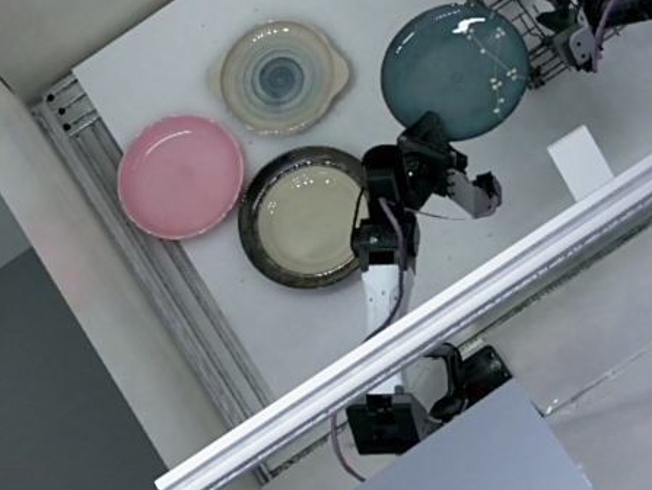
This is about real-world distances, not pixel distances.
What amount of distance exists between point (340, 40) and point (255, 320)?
457 mm

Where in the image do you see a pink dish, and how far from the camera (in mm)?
[187, 199], 4720 mm

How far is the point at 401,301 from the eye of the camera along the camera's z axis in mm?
4141

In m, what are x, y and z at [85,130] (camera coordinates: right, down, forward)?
(-0.374, -0.178, 4.813)

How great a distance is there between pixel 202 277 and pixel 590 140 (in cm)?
127.2

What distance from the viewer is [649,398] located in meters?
4.445

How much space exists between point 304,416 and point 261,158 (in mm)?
1250

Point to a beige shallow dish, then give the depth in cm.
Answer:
(276, 73), 474.0 cm

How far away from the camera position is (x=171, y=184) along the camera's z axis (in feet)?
15.530

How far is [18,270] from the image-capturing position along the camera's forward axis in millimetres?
5600

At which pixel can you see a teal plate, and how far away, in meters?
(441, 48), 4.397 meters

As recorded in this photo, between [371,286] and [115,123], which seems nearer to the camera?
[371,286]

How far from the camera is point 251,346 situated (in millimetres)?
4628

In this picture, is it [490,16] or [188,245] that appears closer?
[490,16]

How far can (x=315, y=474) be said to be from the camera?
4.531 metres

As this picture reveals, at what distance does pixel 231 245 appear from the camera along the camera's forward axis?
4685 millimetres

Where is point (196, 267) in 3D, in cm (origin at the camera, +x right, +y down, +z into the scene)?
(-19.7, 3.4, 468.8)

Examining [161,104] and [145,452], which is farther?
[145,452]

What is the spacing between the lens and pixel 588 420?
4457 millimetres

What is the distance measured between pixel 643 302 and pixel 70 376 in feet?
4.531
